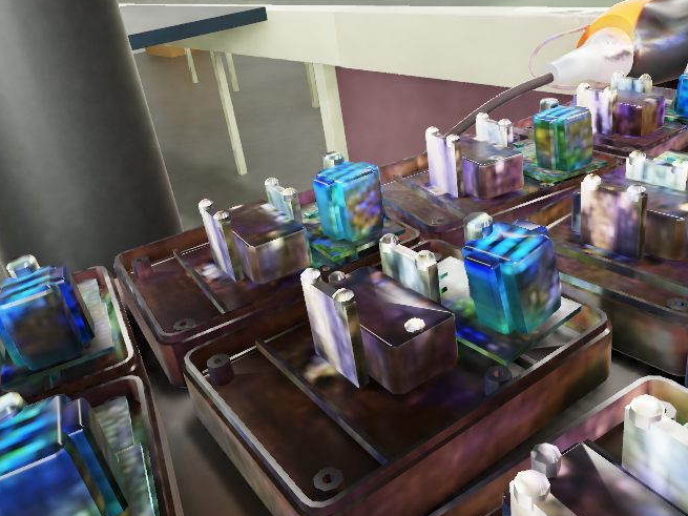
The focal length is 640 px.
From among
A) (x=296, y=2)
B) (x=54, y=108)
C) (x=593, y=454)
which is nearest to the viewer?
(x=593, y=454)

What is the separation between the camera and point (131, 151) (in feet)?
1.778

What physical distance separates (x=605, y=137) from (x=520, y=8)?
1.956 ft

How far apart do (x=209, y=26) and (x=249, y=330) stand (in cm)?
108.4

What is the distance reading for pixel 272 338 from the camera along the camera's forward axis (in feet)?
0.624

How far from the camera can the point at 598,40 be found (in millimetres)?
375

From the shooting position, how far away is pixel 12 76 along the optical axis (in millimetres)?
472

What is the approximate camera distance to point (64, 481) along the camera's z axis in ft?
0.362

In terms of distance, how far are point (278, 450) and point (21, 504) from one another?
0.056 meters

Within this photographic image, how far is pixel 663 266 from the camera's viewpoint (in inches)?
7.63

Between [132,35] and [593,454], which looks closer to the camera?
[593,454]

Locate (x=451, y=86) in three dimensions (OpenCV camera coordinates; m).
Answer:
(0.166, -0.265, 0.979)

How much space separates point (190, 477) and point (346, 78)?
108.9 centimetres

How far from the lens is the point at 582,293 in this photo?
179 mm

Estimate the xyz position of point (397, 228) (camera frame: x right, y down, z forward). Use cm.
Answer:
(1.9, -1.1, 22.7)

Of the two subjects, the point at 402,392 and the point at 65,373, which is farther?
the point at 65,373

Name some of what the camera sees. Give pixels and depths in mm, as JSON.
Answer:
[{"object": "grey-brown cord", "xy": [544, 78], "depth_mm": 364}]

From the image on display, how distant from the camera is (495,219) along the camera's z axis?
0.231 meters
